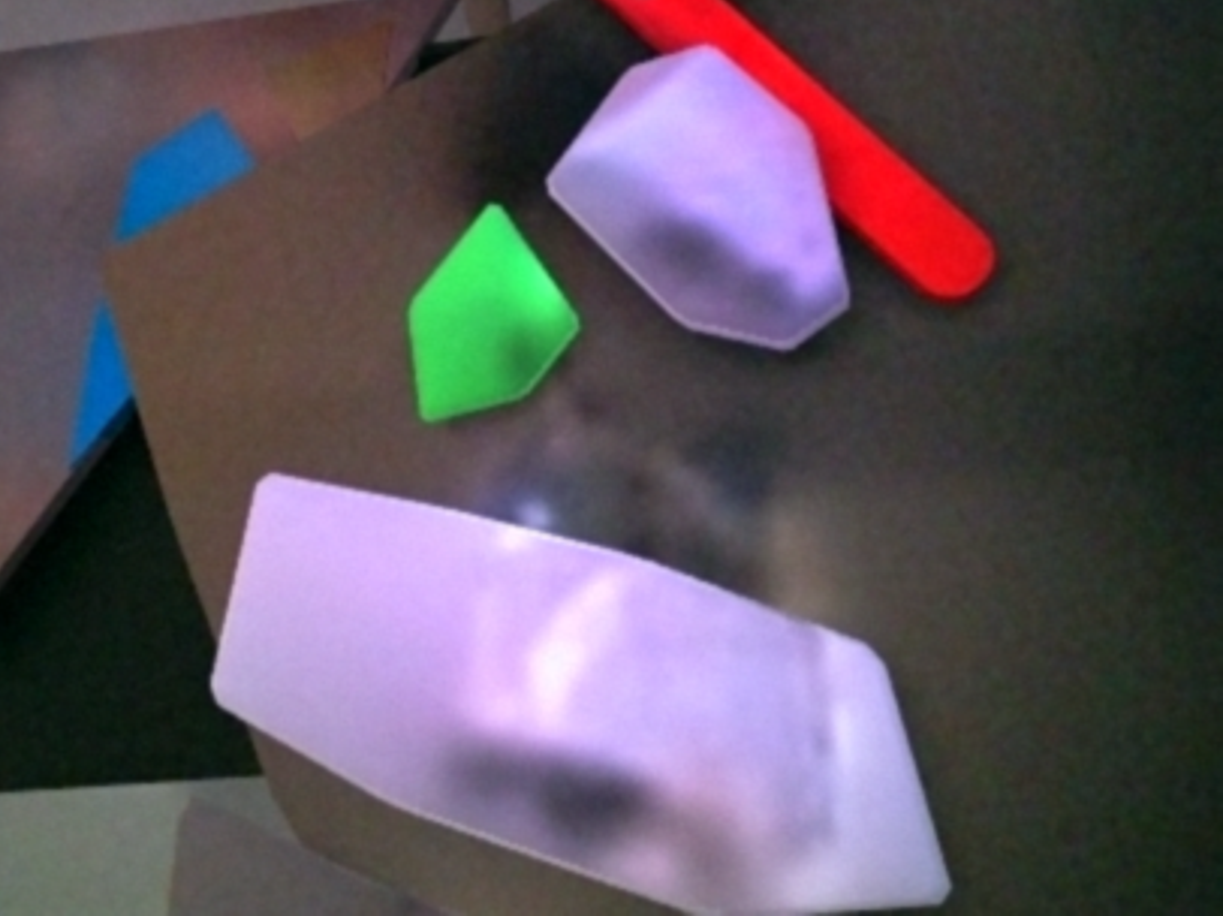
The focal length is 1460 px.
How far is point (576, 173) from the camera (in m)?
0.436
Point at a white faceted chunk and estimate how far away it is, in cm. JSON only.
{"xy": [709, 194], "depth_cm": 41.9}
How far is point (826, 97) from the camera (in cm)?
44.2
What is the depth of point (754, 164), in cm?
41.8
